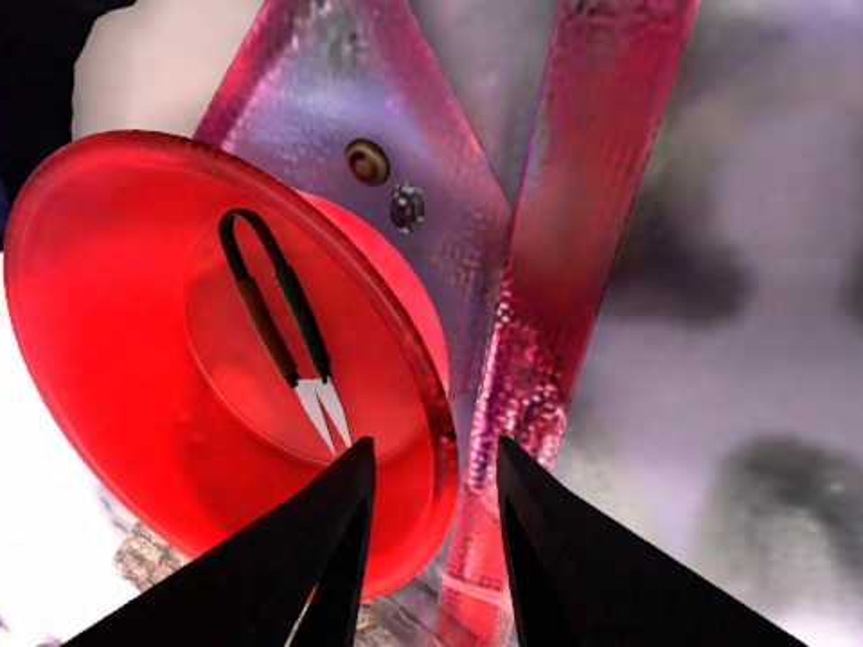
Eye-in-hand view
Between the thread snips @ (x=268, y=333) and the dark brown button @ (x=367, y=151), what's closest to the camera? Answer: the dark brown button
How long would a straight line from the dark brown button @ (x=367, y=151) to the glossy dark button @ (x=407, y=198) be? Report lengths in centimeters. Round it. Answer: 2 centimeters
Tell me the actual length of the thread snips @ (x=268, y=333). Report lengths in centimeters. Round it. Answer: My estimate is 8 centimeters.
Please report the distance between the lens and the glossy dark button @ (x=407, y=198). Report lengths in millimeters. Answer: Around 122 millimeters.
